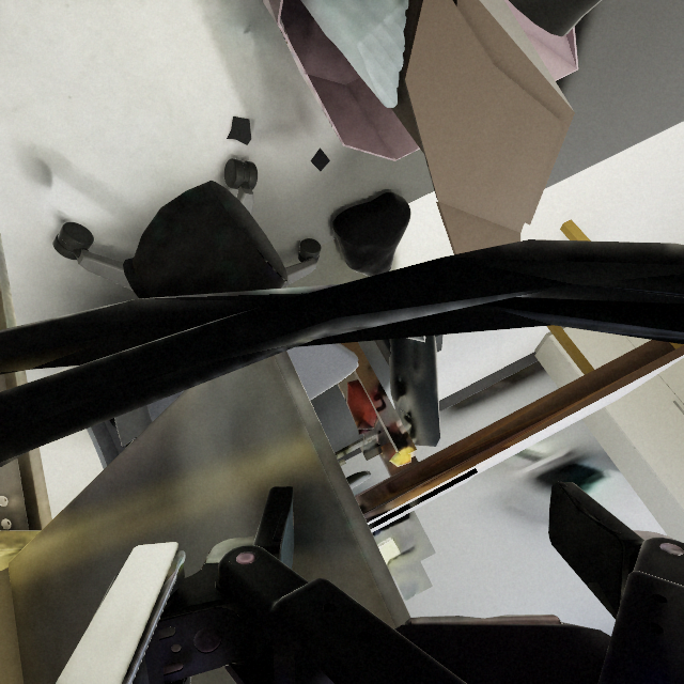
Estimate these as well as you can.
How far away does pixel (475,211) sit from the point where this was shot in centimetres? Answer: Estimated at 59.0 cm.
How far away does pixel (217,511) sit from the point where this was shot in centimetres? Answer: Estimated at 17.4 cm.
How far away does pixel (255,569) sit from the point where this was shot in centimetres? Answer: Estimated at 9.9 cm.
